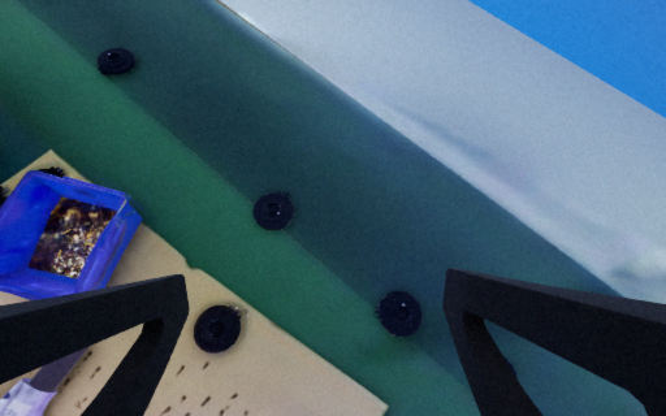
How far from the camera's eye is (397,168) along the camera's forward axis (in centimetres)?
47.8

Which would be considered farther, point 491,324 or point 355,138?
point 355,138

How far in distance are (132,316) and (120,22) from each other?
2.185 feet

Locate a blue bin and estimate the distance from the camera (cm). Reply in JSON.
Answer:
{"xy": [24, 207], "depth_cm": 34.7}

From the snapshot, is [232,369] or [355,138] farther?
[355,138]

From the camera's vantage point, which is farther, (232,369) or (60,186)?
(60,186)

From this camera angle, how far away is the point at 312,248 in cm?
41.0

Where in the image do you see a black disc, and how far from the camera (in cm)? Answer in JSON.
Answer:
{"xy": [225, 324], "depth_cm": 35.0}

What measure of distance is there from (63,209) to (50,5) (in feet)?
1.368

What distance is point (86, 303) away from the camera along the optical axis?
0.199ft

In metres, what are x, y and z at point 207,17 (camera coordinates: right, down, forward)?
(-0.231, -0.351, 0.568)

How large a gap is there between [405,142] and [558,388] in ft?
1.251

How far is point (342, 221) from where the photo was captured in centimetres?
43.1

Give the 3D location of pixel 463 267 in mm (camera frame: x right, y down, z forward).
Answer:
(179, 81, 423)

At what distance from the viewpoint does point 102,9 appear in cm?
54.7

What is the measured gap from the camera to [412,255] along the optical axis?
16.61 inches

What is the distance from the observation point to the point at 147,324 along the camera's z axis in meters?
0.086

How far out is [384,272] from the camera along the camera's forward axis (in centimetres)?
40.8

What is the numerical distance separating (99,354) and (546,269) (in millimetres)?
567
